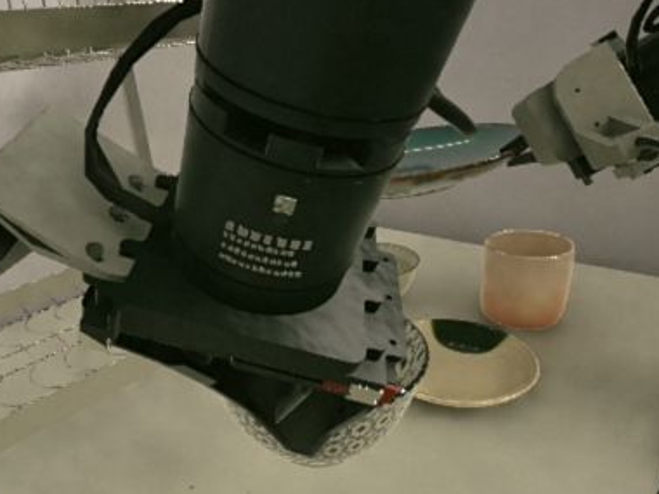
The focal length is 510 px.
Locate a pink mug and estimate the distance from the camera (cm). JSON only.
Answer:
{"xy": [533, 290], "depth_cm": 59.5}

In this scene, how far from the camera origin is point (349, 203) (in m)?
0.125

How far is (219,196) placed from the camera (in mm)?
122

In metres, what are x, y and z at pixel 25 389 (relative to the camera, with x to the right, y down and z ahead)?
(-0.350, 0.163, 0.516)

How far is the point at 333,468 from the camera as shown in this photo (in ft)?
1.370

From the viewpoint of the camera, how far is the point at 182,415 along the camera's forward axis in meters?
0.477

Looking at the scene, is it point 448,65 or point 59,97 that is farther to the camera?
point 448,65

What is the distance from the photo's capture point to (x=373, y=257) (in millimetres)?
180

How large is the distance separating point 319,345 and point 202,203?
5.0 cm

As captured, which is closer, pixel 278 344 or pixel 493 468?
pixel 278 344

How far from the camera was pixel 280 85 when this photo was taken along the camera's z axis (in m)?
0.103

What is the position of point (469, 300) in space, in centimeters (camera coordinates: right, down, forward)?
(16.7, 7.0, 68.9)

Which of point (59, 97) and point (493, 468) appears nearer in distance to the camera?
point (493, 468)

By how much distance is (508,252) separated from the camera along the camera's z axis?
669 mm

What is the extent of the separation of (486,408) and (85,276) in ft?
1.424

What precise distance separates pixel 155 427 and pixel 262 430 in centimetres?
28.4

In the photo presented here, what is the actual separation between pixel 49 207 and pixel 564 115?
0.263 metres

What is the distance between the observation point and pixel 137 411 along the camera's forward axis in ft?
1.579
